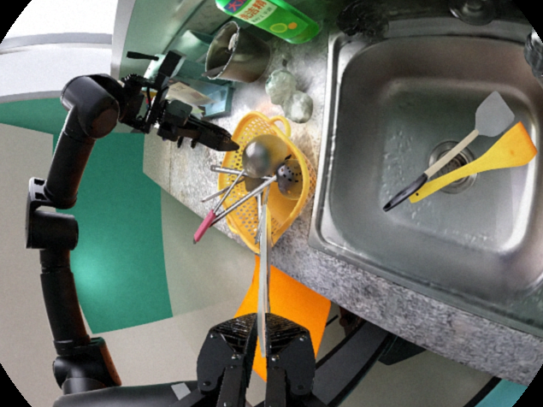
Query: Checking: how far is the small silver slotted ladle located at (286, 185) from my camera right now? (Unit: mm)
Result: It's about 358 mm away.
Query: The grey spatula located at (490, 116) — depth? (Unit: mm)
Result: I'd estimate 231 mm.
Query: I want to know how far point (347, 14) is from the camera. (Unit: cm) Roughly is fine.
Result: Around 26 cm.
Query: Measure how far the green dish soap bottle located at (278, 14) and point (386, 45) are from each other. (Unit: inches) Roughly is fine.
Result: About 8 in.
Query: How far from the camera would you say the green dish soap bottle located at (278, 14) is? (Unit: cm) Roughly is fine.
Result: 28 cm, roughly.
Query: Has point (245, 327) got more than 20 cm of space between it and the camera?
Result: No.
